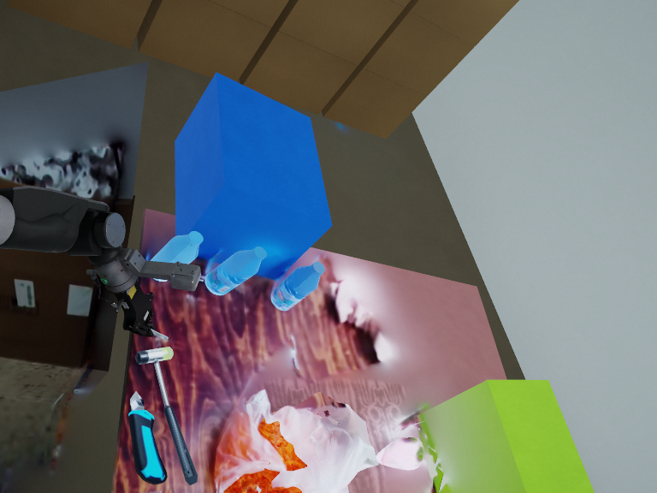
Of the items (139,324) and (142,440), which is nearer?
(142,440)

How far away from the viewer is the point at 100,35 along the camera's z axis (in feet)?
8.399

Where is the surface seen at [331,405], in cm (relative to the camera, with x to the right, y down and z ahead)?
(0.6, 33.7, 117.4)

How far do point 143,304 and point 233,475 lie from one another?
1.178 ft

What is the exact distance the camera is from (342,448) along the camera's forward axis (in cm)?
110.2

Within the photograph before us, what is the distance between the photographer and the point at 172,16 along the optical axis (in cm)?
256.3

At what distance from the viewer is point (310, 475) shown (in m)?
1.008

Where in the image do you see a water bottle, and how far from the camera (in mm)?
(229,278), 1182 mm

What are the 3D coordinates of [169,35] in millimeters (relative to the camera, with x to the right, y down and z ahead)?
(-758, -1007, 2642)

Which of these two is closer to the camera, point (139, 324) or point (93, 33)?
point (139, 324)

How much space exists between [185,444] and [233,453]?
0.090m

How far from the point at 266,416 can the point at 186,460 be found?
0.524 feet

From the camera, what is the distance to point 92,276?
3.278 ft

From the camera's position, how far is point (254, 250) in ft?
3.674

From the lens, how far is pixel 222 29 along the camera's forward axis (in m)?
2.681

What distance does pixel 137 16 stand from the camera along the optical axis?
2.523m

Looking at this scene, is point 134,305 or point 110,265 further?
point 134,305

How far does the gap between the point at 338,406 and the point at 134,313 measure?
45.0cm
